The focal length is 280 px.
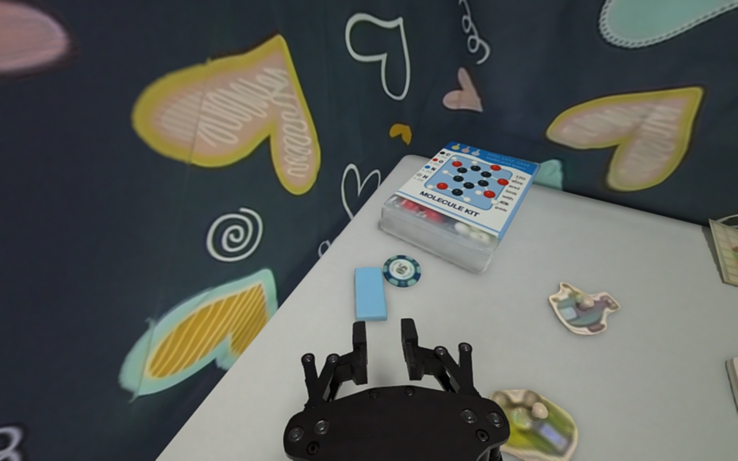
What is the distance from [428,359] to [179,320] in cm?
17.4

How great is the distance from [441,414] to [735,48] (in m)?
0.373

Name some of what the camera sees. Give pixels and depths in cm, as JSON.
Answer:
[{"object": "poker chip", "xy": [396, 269], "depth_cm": 29.9}, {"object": "blue rectangular block", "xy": [370, 282], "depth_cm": 28.1}, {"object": "clear plastic kit box", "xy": [405, 230], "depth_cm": 32.0}]

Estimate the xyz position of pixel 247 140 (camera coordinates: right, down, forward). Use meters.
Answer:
(-0.086, -0.064, 0.198)

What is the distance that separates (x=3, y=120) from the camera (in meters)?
0.103

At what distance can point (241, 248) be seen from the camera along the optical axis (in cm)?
22.7

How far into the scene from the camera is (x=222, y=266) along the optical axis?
21.6 centimetres

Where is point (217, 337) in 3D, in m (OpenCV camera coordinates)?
(-0.130, 0.091, 0.239)

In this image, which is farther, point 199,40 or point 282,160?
point 282,160

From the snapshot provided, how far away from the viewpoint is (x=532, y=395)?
214 mm

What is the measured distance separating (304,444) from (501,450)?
159mm

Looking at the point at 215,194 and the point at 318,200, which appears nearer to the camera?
the point at 215,194

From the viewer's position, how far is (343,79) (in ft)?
0.870

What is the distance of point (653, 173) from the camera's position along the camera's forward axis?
316mm

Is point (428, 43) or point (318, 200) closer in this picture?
point (318, 200)

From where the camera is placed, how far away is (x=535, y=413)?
7.78 inches

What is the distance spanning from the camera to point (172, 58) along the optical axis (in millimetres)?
142

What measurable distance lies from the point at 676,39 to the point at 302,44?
322 mm
